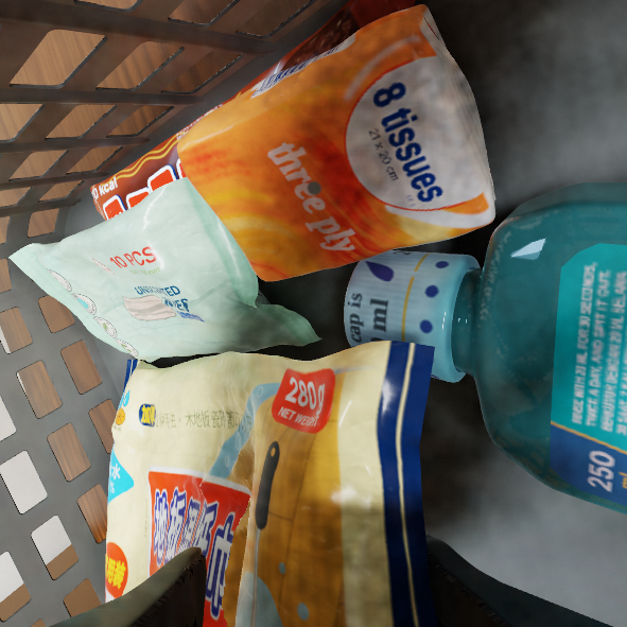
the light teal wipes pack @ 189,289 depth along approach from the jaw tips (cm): 5.0
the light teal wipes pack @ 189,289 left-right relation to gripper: left
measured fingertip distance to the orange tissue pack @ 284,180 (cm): 9.7
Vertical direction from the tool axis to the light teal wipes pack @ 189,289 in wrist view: up
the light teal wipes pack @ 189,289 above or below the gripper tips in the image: above
